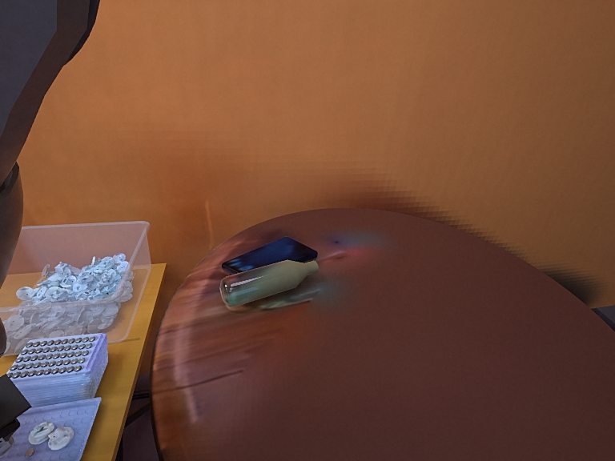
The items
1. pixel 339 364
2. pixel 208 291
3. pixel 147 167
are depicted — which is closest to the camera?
pixel 339 364

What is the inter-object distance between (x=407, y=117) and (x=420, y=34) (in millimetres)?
190

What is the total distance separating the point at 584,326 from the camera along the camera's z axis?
504 millimetres

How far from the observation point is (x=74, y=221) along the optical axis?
791mm

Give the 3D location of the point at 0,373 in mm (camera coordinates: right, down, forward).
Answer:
(-595, 277, 589)

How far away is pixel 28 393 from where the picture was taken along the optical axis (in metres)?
0.518

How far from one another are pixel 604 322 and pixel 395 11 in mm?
742

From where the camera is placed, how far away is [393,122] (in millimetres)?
832

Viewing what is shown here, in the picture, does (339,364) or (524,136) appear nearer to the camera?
(339,364)

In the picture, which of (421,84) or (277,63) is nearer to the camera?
(277,63)

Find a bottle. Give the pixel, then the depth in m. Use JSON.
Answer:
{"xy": [285, 278], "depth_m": 0.499}

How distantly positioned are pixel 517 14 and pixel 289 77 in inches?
23.19

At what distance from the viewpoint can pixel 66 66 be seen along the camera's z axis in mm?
620

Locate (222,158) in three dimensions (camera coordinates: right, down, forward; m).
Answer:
(-0.220, -0.185, 0.786)

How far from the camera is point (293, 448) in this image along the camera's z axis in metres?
0.327

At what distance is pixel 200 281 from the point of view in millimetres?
539

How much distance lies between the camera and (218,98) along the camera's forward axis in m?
0.710

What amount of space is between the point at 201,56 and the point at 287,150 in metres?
0.285
